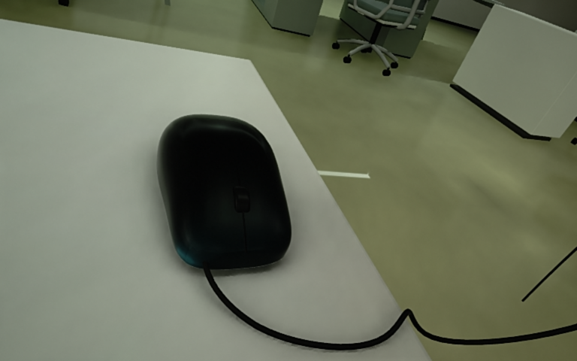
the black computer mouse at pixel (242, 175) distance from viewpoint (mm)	179
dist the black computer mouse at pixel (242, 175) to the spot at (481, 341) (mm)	140
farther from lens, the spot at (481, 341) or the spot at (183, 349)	spot at (481, 341)
